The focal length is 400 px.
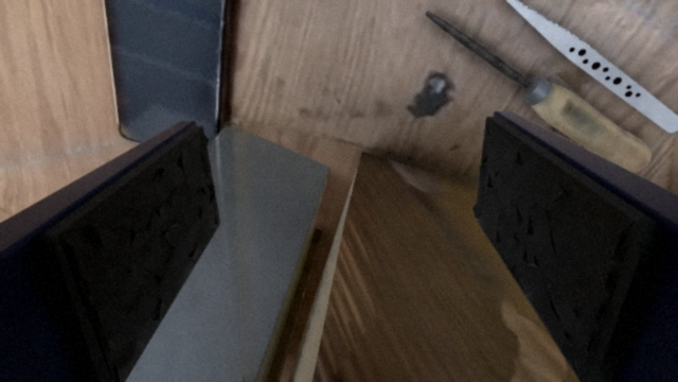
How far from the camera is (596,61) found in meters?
0.22

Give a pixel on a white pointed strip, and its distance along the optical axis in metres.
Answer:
[569,40], 0.218 metres

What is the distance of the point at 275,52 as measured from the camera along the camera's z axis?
25.9 cm

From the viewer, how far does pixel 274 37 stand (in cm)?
25.3

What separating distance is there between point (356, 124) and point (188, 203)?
21.2 centimetres

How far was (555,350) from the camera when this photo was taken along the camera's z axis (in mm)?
149

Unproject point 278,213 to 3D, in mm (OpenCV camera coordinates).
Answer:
(-39, 15, 254)

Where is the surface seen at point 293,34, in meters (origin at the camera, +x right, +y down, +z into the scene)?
(-0.028, -0.098, 0.250)

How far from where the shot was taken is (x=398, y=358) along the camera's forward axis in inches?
5.04

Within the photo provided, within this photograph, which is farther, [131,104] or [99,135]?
[99,135]

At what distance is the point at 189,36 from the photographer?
0.25 meters

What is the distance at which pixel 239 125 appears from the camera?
11.80 inches

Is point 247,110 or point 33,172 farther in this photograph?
point 33,172

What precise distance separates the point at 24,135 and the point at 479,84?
1.231ft

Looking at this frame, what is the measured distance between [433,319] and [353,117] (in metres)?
0.17

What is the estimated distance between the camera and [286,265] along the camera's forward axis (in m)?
0.23

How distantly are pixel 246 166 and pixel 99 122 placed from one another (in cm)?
14.5

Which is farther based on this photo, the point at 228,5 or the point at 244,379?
the point at 228,5
